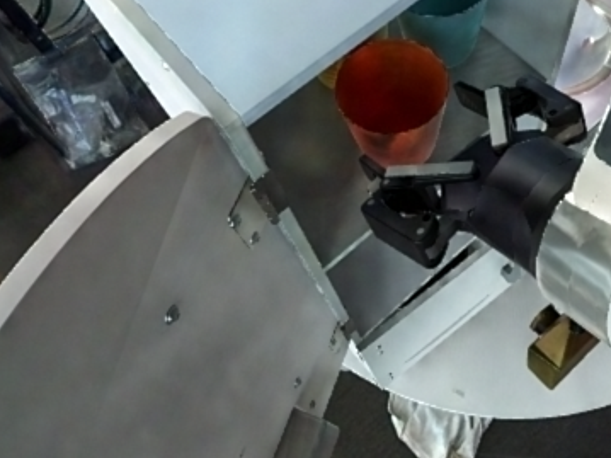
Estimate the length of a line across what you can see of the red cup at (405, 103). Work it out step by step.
Actual size ≈ 7.8 cm
Edges: (337, 103), (445, 103)
Apparent size = 445 − 337 = 108 px
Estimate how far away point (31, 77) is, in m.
1.922
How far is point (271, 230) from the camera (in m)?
0.366
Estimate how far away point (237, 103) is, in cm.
27.3
